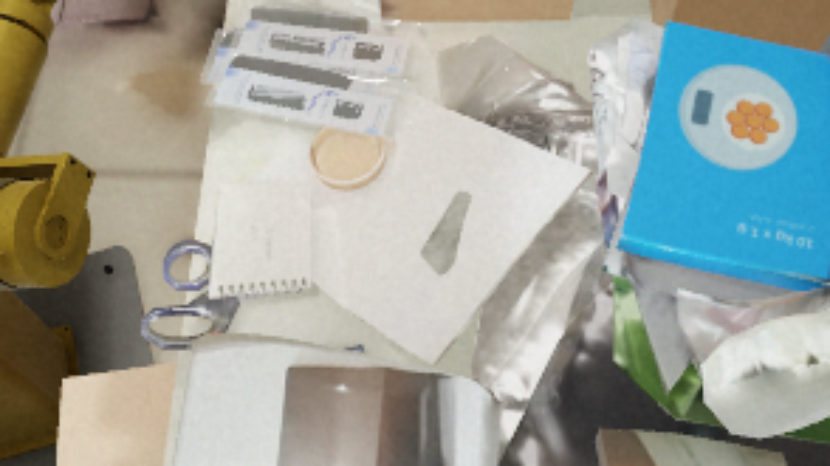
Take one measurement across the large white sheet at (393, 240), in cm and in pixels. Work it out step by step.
Physical size ≈ 22.7 cm
Endpoints: (341, 304), (488, 125)
Size in the image = √((488 - 341)² + (304 - 125)²) = 232 px
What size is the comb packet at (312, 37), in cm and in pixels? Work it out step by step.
Physical size ≈ 21.7 cm
Endpoints: (237, 28), (428, 51)
Size in the image = √((428 - 237)² + (51 - 28)²) = 192 px
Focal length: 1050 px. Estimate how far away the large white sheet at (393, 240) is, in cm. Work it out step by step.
Depth = focal length · physical size / size in the image = 1050 · 22.7 / 232 = 102.7 cm
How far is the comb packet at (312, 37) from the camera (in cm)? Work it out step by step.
Depth = focal length · physical size / size in the image = 1050 · 21.7 / 192 = 118.7 cm
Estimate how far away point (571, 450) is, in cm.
86.5
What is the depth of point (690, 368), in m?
0.782
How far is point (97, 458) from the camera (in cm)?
102.7
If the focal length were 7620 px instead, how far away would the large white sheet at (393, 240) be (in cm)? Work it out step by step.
Depth = focal length · physical size / size in the image = 7620 · 22.7 / 232 = 745.6 cm
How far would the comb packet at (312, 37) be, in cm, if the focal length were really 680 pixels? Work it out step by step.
Depth = focal length · physical size / size in the image = 680 · 21.7 / 192 = 76.9 cm
